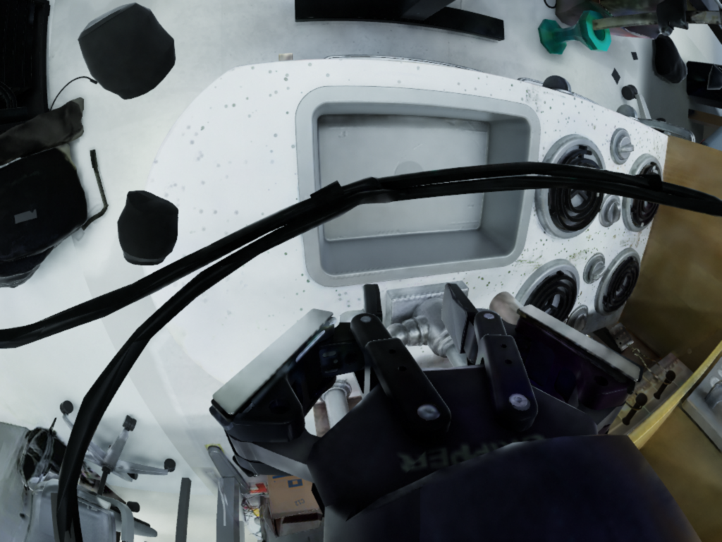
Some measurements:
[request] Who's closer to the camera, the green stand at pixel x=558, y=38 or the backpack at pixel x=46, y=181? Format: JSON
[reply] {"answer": "backpack"}
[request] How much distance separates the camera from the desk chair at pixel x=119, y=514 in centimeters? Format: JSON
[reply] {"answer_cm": 70.2}
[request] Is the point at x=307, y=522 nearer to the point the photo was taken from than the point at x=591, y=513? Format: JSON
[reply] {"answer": false}
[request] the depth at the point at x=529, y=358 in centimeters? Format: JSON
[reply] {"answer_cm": 11.7}
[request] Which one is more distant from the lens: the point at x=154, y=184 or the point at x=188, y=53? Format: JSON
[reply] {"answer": "point at x=188, y=53"}
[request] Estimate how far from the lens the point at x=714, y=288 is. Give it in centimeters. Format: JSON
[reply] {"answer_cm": 26.9}
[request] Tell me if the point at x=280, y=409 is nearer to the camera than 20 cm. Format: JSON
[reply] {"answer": true}
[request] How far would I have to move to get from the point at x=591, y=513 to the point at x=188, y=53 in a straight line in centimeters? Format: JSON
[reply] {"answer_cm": 92.4}
